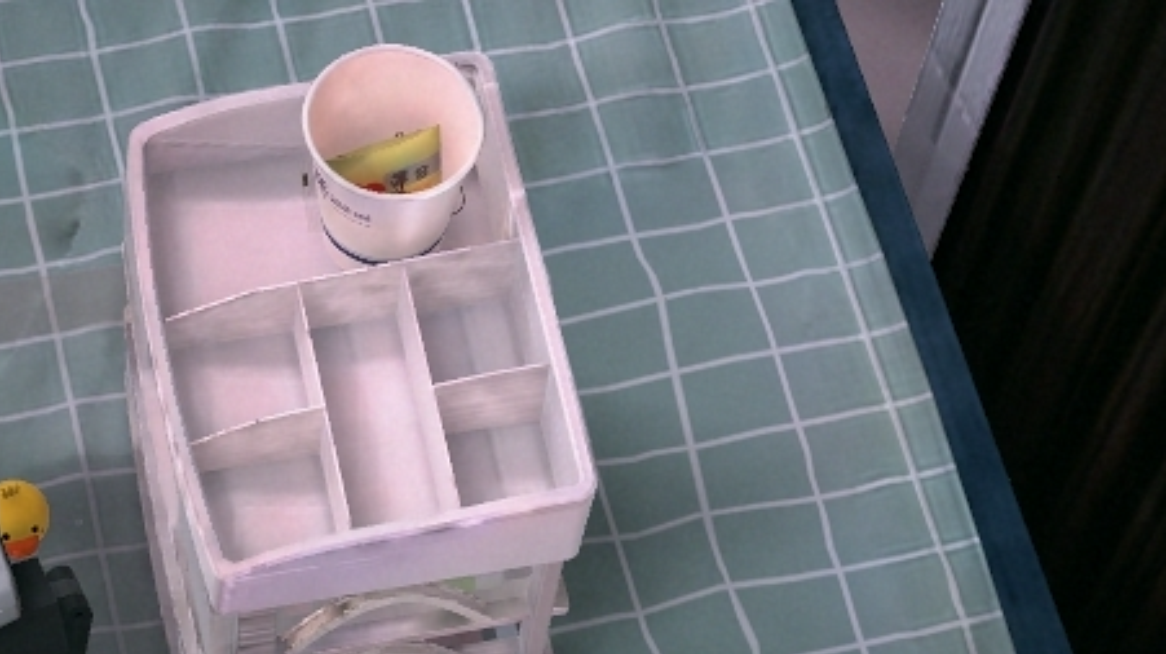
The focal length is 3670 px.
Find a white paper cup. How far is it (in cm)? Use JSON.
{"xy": [383, 81], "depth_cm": 153.3}
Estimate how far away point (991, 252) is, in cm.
204.0
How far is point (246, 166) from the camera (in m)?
1.589
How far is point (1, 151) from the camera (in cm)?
180.2
